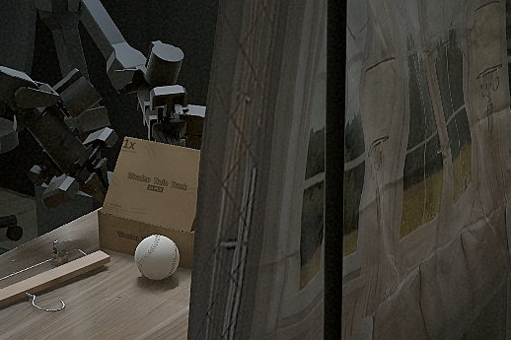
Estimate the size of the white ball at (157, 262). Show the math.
Real size ≈ 7.4 cm
Opposite edges: (157, 234), (157, 279)
Size in pixels = 279 − 234 = 45 px
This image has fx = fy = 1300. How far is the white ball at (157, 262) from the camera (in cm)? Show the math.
Distance from the camera = focal length × real size ÷ size in pixels = 1300 × 7.4 ÷ 45 = 213.8 cm
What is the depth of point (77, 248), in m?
2.26
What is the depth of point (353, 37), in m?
1.52
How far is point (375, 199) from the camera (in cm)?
167.6
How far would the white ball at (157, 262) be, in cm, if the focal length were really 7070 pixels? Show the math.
Distance from the camera = focal length × real size ÷ size in pixels = 7070 × 7.4 ÷ 45 = 1162.6 cm
